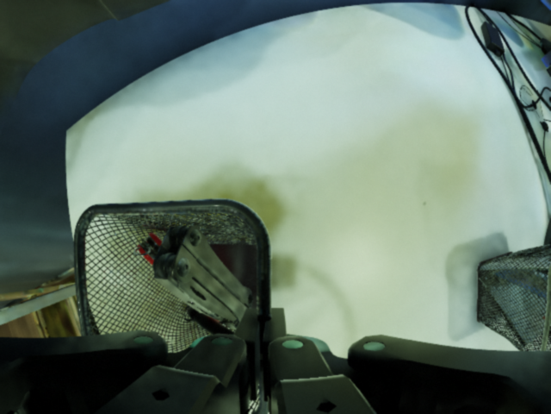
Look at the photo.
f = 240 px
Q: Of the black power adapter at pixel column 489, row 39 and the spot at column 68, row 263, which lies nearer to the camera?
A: the black power adapter at pixel column 489, row 39
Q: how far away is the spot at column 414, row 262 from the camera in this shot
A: 189 mm
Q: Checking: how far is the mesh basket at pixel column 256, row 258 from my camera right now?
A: 186 mm
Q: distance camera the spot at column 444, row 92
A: 212 mm
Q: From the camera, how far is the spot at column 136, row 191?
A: 220 mm
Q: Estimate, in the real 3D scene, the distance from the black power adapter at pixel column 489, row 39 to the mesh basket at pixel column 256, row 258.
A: 478 mm
